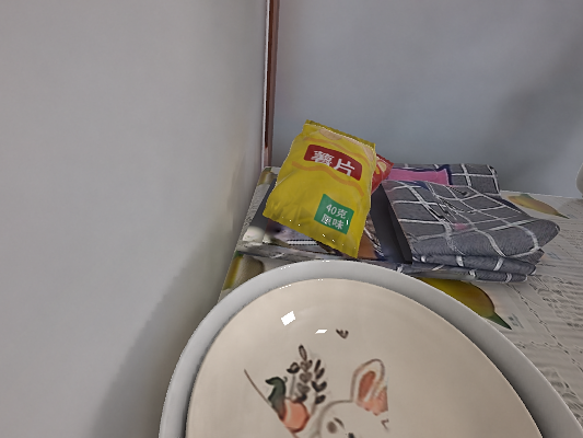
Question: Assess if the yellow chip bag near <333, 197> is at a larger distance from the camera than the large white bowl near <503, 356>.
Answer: Yes.

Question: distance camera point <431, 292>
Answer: Roughly 21.4 cm.

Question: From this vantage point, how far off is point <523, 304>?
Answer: Roughly 30.9 cm.

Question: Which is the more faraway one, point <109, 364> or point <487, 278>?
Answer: Point <487, 278>.

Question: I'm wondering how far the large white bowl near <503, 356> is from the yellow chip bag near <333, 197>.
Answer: Roughly 19.3 cm.

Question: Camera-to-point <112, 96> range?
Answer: Roughly 12.5 cm.

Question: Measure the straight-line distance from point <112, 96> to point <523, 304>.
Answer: Roughly 40.0 cm.

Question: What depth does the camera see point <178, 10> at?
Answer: Roughly 17.8 cm.

